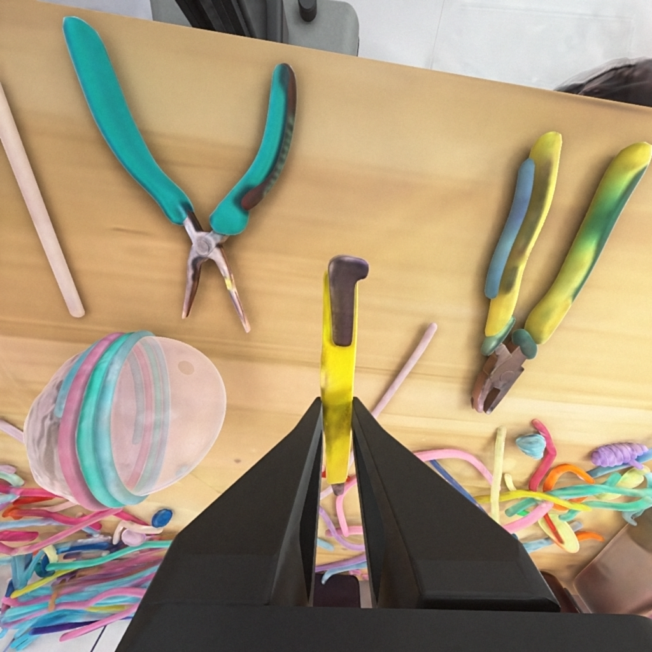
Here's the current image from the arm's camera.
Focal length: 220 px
<question>What is the Euclidean distance from the gripper fingertips to the teal handled pliers located at (117,123)? Measure in inches. No need to be exact.</question>
<answer>7 in.</answer>
<question>Where does the pink curved strand located at (446,454) sit relative to the end effector, in its frame, along all three axes? Measure in inches. No need to be exact.</question>
<answer>Right by 5 in; down by 5 in; forward by 3 in.</answer>
